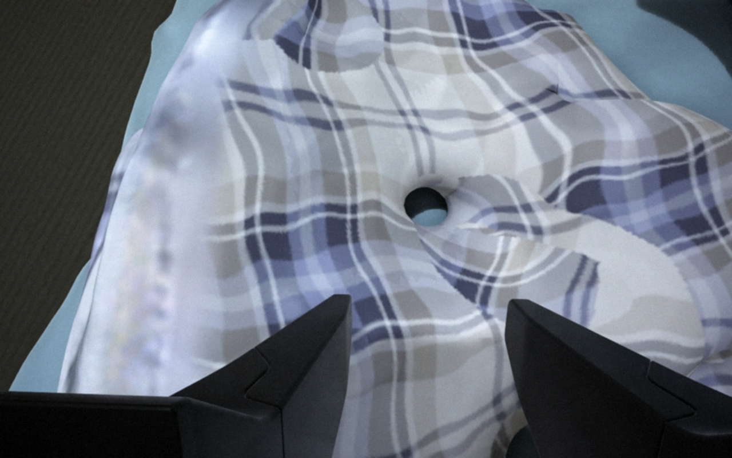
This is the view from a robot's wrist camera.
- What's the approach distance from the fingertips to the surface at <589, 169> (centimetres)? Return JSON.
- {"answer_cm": 6.2}
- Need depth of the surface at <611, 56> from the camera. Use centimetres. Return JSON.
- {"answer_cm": 21.2}
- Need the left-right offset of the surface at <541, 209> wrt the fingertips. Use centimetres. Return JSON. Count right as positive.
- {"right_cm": 4.3}
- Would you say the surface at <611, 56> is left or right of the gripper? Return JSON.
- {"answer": "right"}
